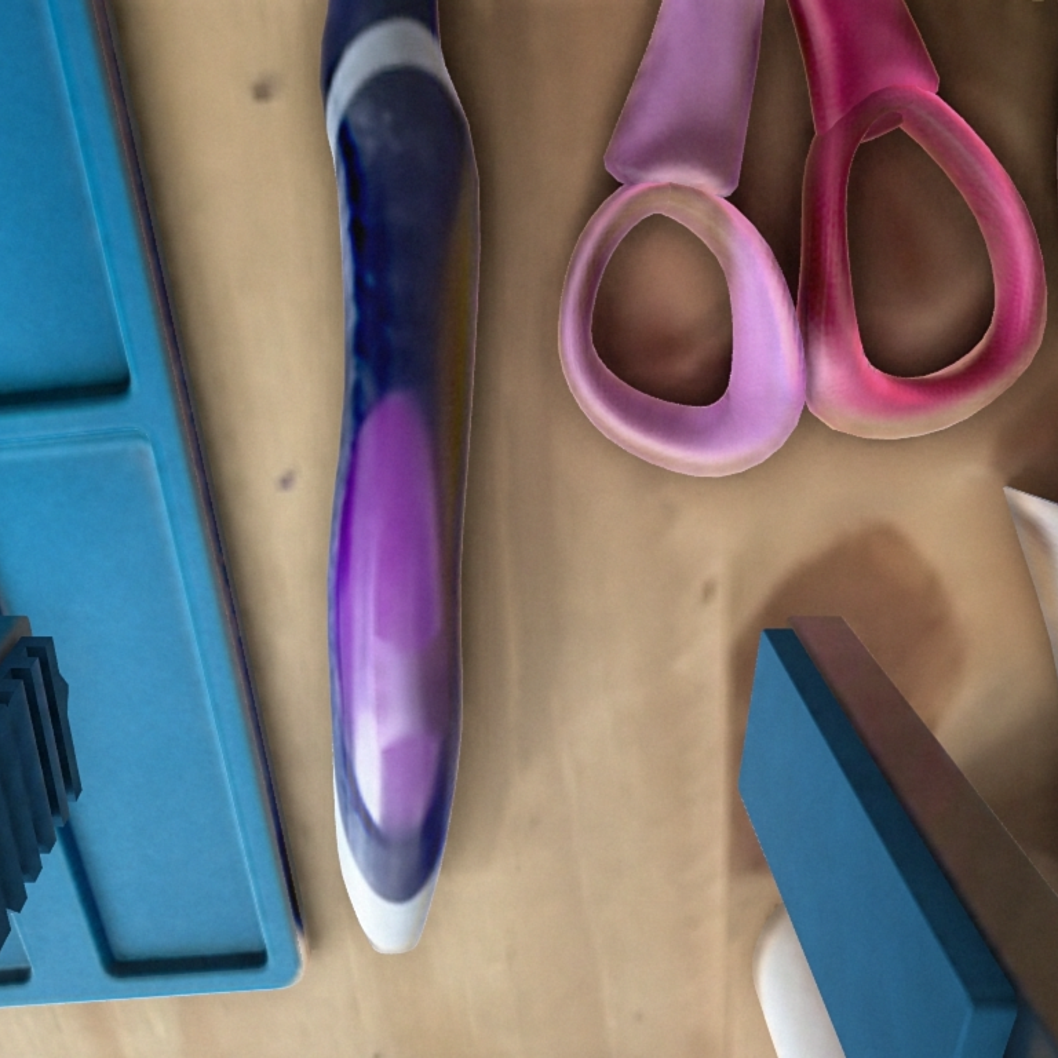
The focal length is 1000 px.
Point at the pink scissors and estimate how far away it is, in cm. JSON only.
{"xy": [668, 157], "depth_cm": 10.4}
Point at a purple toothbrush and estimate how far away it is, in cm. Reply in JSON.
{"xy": [400, 318], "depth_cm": 10.6}
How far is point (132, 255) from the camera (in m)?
0.11
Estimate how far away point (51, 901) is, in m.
0.15
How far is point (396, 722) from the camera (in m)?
0.13
